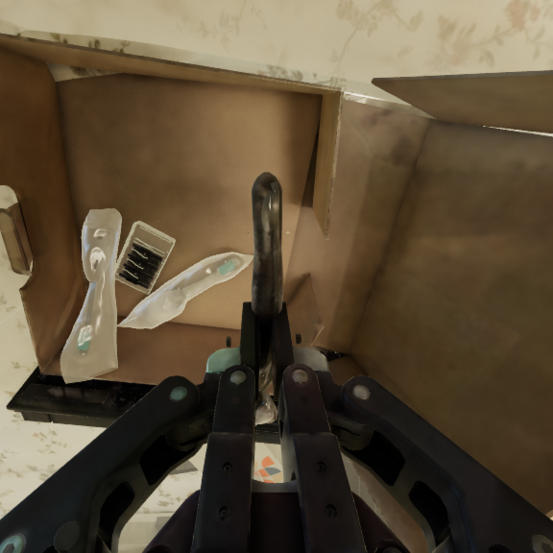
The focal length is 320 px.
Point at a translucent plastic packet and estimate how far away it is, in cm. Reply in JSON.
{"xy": [220, 268], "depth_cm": 34.4}
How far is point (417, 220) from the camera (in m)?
0.302
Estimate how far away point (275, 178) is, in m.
0.111
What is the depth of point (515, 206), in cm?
22.8
